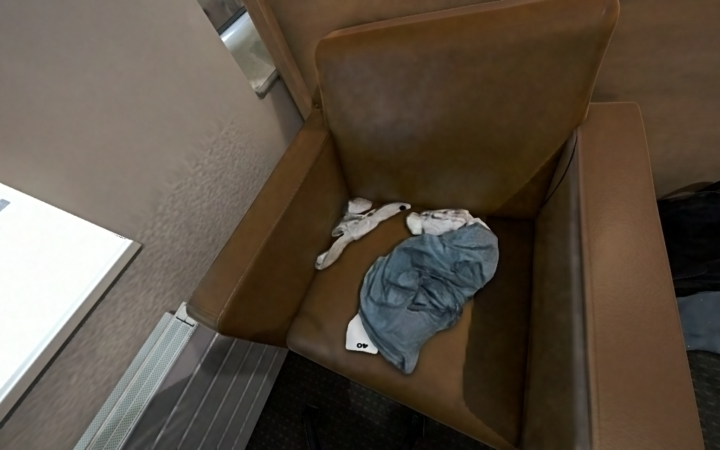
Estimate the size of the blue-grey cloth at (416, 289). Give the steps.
Real size ≈ 36.6 cm
Edge pixels: (371, 341), (477, 222)
Size in pixels = √((477 − 371)² + (341 − 222)²) = 159 px
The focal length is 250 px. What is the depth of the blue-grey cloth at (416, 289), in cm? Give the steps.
Depth = focal length × real size ÷ size in pixels = 250 × 36.6 ÷ 159 = 57.5 cm
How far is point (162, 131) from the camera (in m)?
0.58
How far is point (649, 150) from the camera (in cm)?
69.2
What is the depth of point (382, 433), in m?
0.88
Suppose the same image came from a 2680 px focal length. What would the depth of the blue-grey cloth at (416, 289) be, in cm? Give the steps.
Depth = focal length × real size ÷ size in pixels = 2680 × 36.6 ÷ 159 = 616.9 cm
